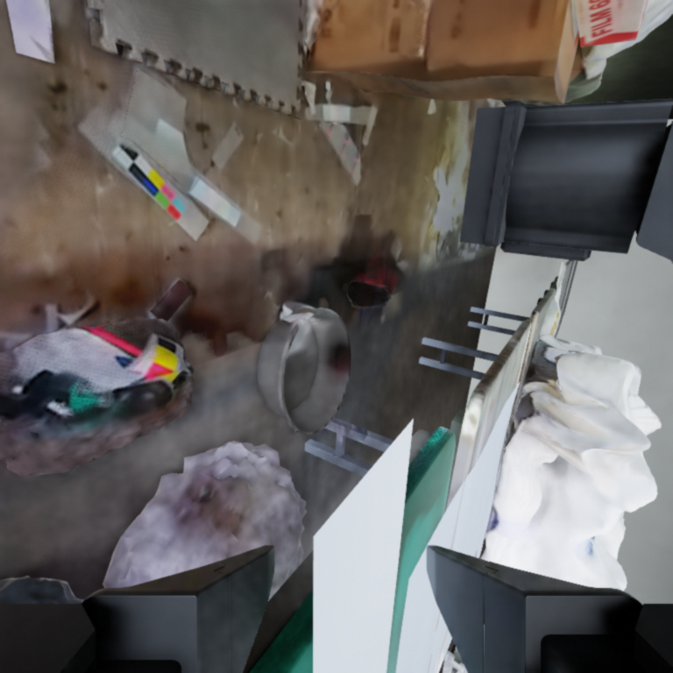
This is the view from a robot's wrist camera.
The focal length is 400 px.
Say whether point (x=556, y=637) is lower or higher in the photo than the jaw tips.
lower
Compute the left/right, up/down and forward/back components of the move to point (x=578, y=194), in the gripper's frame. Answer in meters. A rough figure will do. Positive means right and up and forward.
(0.10, 0.15, 0.02)
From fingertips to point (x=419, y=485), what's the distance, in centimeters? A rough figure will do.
12
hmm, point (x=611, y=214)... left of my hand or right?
right
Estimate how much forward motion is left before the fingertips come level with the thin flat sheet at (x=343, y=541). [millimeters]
9
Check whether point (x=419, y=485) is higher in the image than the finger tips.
yes
